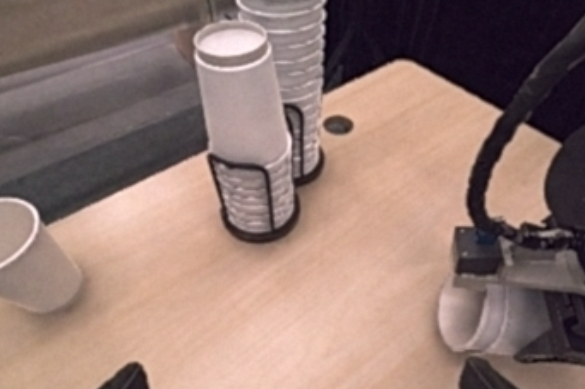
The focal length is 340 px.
lateral move to align with the spot at pixel (146,359) (inches; use signs: + is left):
6.3
depth to the spot at pixel (146,359) (inches):
13.9
the spot at pixel (398,328) distance along gripper axis (inches):
7.8
